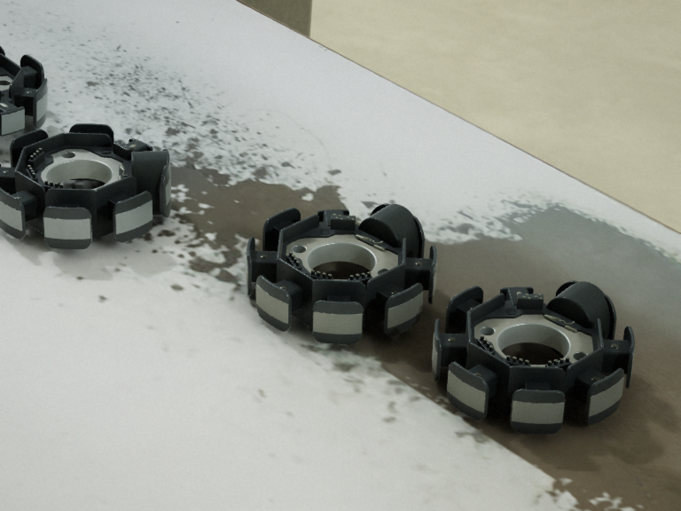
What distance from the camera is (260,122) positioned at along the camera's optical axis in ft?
3.689

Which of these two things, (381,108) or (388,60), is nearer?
(381,108)

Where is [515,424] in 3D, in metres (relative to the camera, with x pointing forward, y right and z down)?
(0.898, 0.071, 0.069)

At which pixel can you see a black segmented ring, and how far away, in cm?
(492, 375), 90.5 cm

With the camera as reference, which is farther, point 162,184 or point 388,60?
point 388,60

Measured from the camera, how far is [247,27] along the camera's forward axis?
4.010ft

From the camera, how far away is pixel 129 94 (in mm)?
1142

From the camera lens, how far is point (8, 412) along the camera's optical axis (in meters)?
0.891

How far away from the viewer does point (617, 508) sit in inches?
34.00

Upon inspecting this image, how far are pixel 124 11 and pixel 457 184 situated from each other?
0.251 meters

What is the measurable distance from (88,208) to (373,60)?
6.955ft

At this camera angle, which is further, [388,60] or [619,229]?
[388,60]

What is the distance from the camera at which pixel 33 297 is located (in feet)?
3.171

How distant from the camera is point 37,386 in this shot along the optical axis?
0.908 m

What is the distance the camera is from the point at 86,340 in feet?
3.085

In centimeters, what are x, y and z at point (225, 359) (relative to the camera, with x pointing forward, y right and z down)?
(93.5, -4.9, 4.4)

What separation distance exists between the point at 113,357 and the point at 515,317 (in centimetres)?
17.2

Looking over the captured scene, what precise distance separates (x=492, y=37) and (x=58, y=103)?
2.111 m
